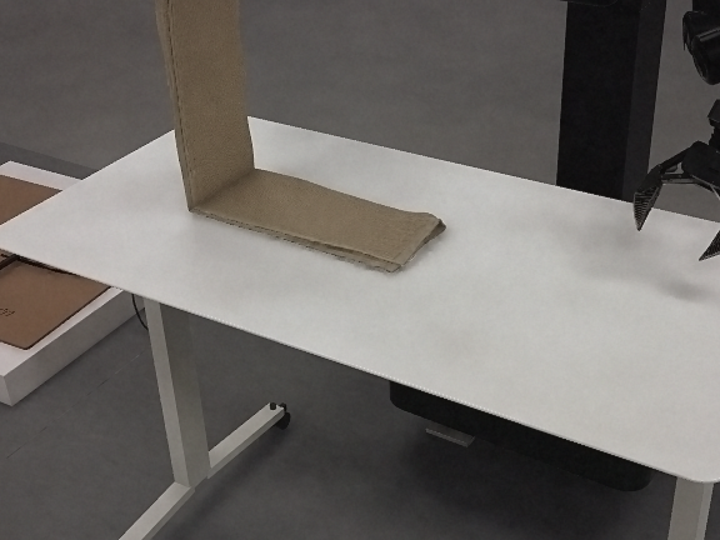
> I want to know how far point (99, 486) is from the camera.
about 2.38 meters
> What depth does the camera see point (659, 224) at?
about 1.68 meters
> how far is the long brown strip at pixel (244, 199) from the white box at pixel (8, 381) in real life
about 1.10 meters
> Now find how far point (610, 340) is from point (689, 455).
about 0.24 meters
